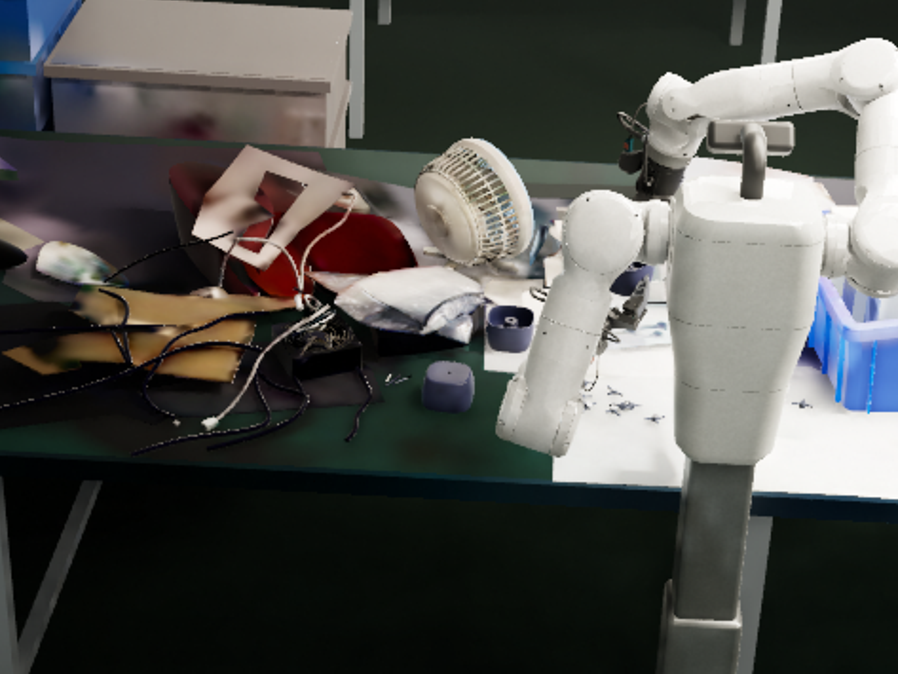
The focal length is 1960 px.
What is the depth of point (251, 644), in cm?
392.5
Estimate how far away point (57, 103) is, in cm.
425.1
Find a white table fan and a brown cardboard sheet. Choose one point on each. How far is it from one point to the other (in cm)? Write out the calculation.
White table fan: pixel (437, 196), depth: about 369.8 cm
Brown cardboard sheet: pixel (97, 348), depth: about 335.1 cm
Offset in the image plane: about 61.8 cm
Depth offset = 369.8 - 335.1 = 34.7 cm
Distance = sqrt(offset in the image plane^2 + depth offset^2) = sqrt(61.8^2 + 34.7^2) = 70.9 cm
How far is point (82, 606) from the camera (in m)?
4.00
